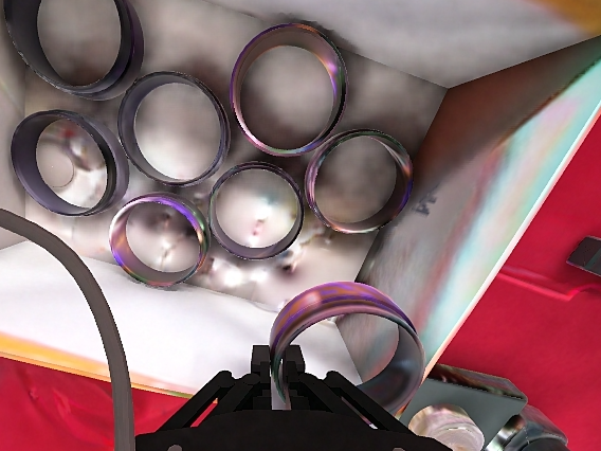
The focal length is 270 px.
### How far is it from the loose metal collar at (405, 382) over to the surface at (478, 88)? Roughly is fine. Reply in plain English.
Straight line: 17 centimetres.

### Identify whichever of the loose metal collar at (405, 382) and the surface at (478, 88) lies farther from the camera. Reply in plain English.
The surface at (478, 88) is the farther one.

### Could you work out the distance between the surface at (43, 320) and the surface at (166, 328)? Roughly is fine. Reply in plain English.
Around 7 centimetres.

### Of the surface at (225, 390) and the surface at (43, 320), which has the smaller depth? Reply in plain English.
Should be the surface at (225, 390).

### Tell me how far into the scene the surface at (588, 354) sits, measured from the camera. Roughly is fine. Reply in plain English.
Its depth is about 30 centimetres.

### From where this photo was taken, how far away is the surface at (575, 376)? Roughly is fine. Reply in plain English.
About 31 centimetres.

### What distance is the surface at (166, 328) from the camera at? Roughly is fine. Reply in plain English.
Roughly 16 centimetres from the viewpoint.

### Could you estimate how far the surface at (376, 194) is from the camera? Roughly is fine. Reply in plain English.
Maybe 22 centimetres.

